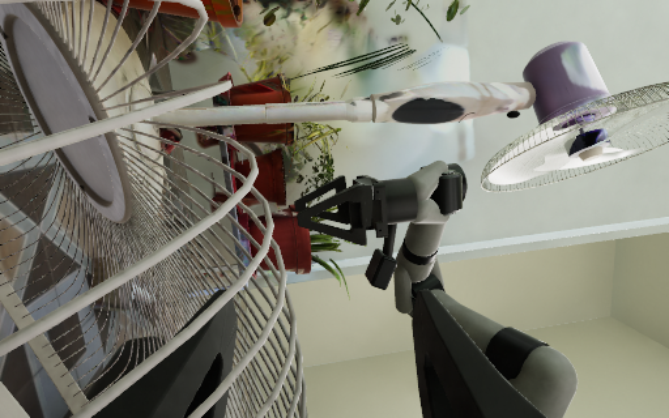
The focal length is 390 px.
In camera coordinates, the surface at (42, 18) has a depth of 16cm.
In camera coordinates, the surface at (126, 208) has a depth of 20cm.
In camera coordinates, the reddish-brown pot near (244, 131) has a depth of 100cm.
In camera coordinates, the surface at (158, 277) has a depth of 22cm.
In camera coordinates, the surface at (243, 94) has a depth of 98cm.
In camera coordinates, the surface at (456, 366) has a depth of 7cm.
